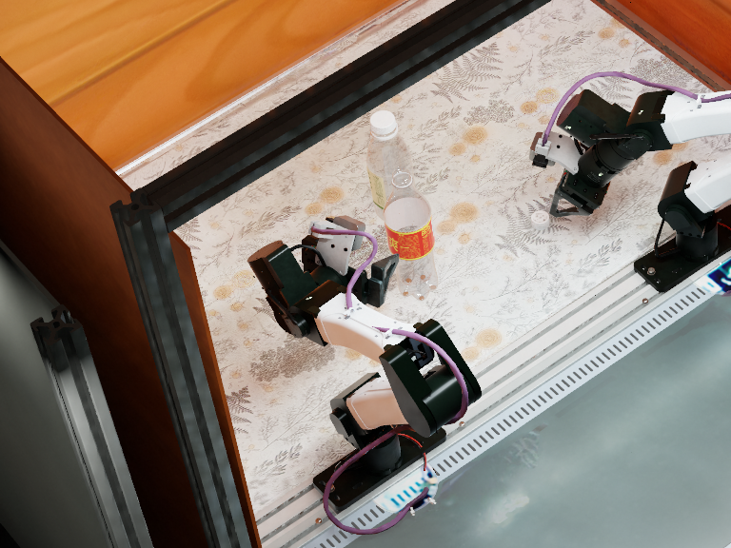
narrower than 0.1 feet, the clear bottle at [412, 225]? (yes/no) Answer: No.
